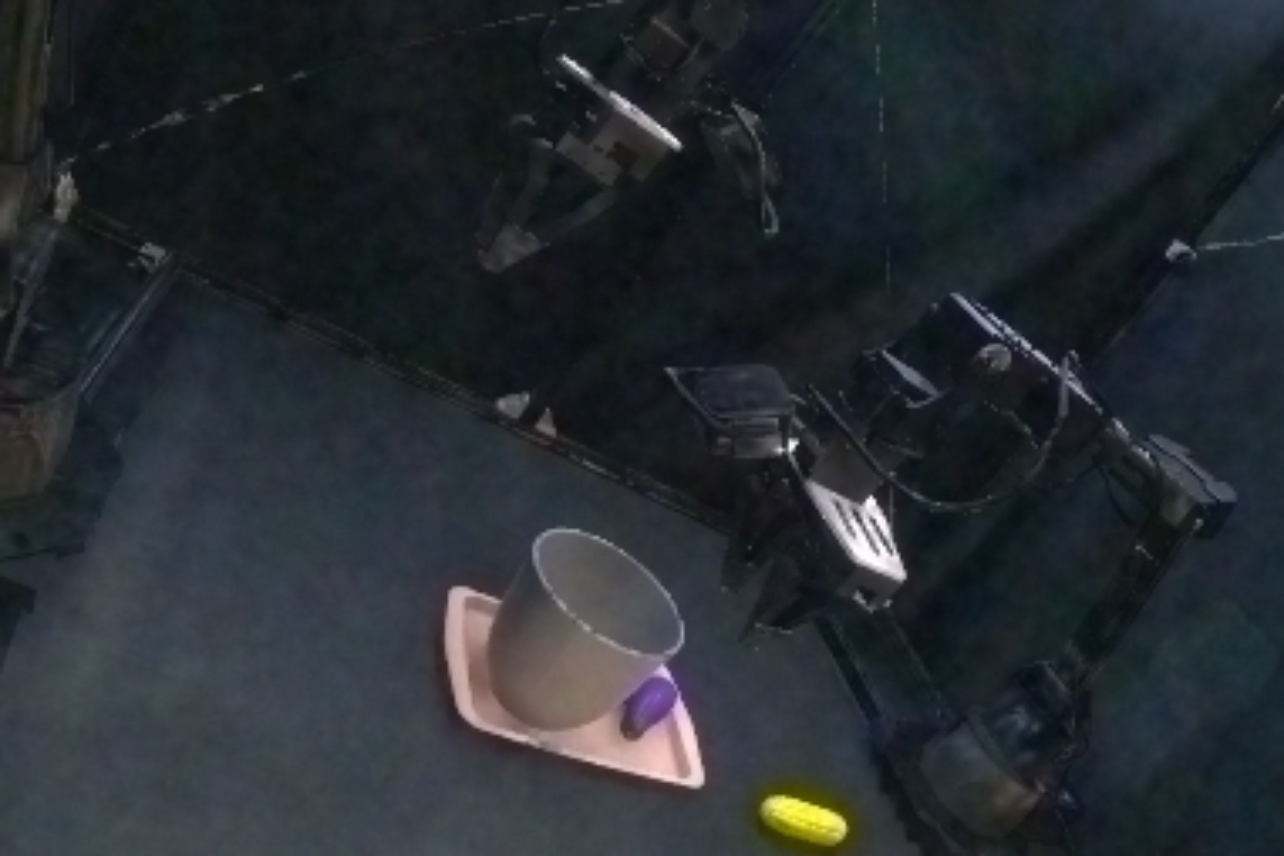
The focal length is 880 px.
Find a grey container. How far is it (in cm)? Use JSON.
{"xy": [540, 638], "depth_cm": 55.7}
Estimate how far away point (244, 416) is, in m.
0.663
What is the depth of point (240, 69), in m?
0.685
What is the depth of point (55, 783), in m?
0.330
